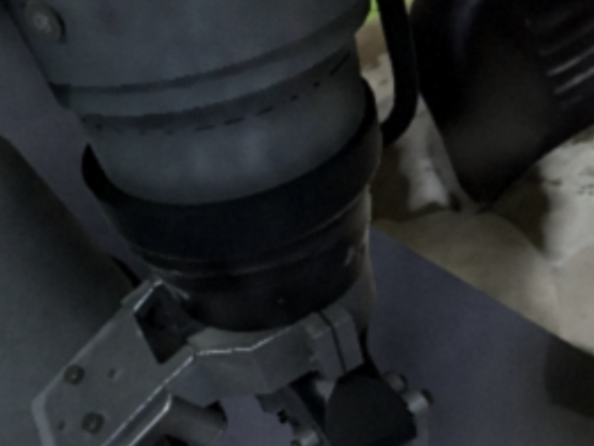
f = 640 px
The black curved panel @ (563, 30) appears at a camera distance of 674 millimeters.
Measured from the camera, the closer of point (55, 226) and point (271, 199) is point (271, 199).
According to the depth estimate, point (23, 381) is 320 millimeters from the camera.
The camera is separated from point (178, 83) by 112 millimeters.
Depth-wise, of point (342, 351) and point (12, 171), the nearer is point (342, 351).
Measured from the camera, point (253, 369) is 160 millimeters away.
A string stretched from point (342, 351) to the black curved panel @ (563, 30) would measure 625 millimeters.
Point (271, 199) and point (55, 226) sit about 275 millimeters from each other.
